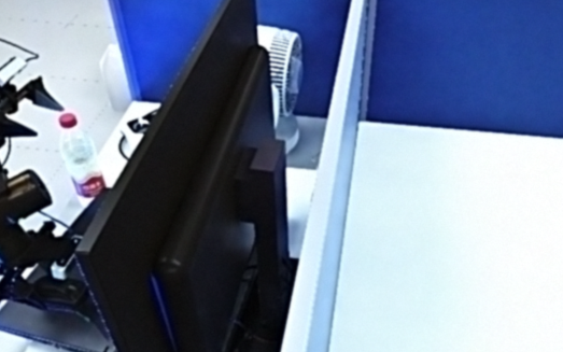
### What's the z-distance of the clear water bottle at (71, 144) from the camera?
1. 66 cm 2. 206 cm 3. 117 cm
3

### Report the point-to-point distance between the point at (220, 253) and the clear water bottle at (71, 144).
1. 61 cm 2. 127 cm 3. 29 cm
1

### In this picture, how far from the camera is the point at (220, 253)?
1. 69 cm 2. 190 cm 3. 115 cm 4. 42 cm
1

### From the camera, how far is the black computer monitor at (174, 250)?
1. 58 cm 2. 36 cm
1

